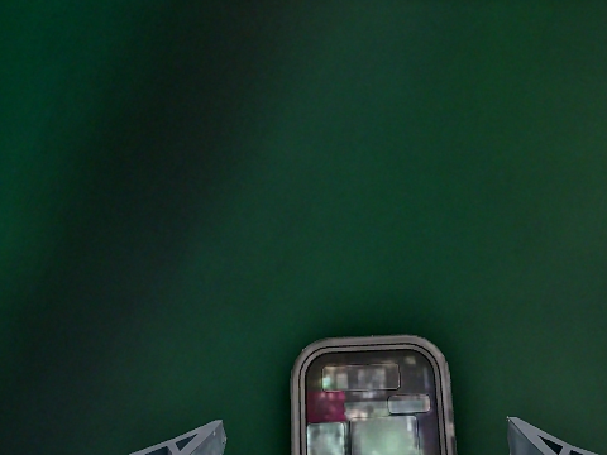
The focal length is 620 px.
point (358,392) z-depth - 14.1 centimeters
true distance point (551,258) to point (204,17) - 11.8 centimeters
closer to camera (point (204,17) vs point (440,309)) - point (440,309)
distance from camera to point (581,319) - 14.5 centimeters
